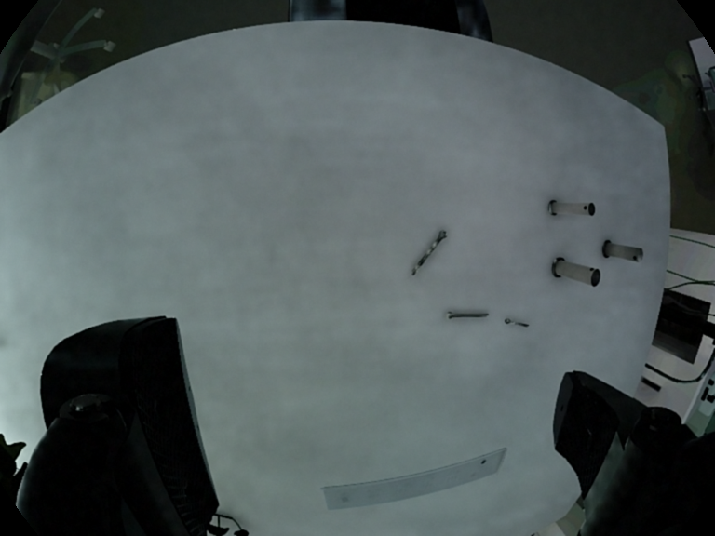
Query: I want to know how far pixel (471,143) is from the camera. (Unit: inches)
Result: 10.3 in
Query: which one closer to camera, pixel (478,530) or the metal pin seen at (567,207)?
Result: The metal pin seen at (567,207)
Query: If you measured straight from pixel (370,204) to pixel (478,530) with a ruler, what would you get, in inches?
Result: 29.0 in
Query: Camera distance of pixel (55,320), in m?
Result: 0.227 m
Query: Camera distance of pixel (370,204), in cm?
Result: 26.0 cm
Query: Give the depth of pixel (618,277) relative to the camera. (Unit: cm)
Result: 33.1 cm
